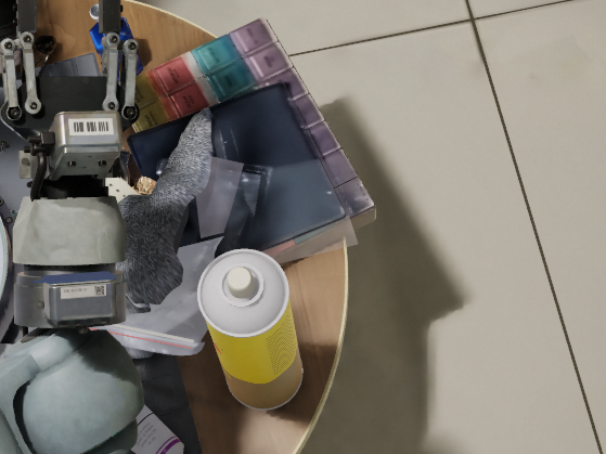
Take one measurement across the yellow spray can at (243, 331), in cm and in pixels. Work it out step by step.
Physical size ≈ 6.2 cm
Endpoints: (213, 342), (292, 316)
Size in the image = sqrt((292 - 213)^2 + (342 - 316)^2) = 83 px
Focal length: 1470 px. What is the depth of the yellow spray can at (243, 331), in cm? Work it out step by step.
Distance = focal length * physical size / size in the image = 1470 * 6.2 / 83 = 109.8 cm
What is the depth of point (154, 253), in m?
1.202
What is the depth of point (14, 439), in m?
0.922
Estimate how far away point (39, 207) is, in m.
0.942
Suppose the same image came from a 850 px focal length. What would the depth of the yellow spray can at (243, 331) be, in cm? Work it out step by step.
Distance = focal length * physical size / size in the image = 850 * 6.2 / 83 = 63.5 cm
